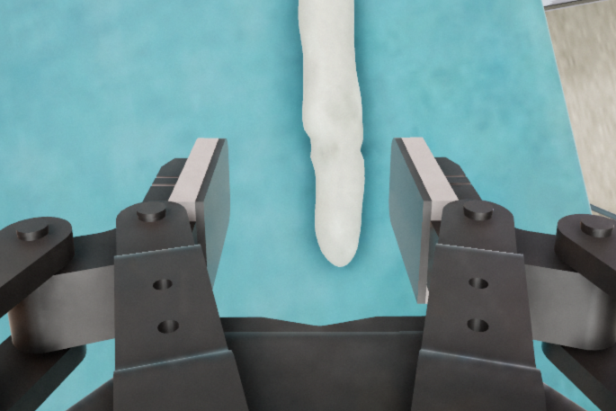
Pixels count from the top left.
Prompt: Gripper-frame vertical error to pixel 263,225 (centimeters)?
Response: Down 5.8 centimeters

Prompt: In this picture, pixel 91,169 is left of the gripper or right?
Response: Left

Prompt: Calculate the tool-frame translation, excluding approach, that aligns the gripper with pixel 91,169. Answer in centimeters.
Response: Left 8.4 centimeters and down 3.8 centimeters

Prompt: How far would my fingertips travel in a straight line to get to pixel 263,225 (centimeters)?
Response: 10.7 centimeters

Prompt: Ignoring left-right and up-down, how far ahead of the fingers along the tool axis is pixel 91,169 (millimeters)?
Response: 98 millimeters

